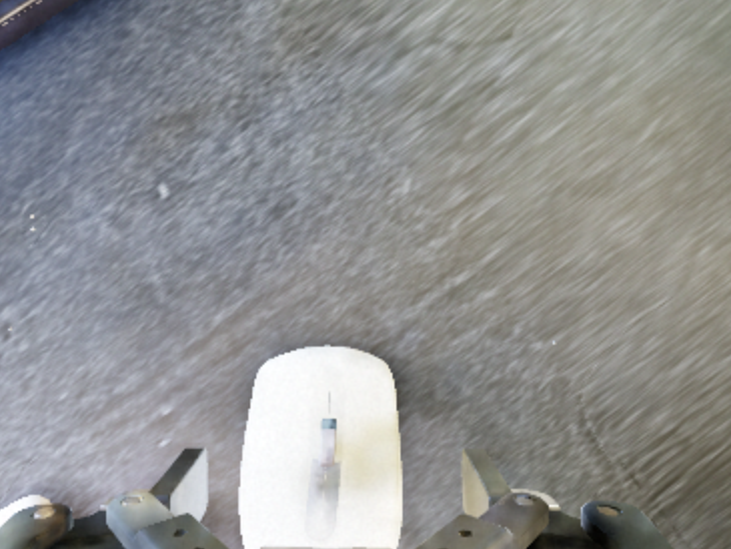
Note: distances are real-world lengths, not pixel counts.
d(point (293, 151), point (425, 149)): 2.1 inches
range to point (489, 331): 8.7 inches
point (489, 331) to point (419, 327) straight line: 1.1 inches
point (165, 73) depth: 8.3 inches
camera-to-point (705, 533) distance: 9.0 inches
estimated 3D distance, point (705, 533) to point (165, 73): 11.6 inches
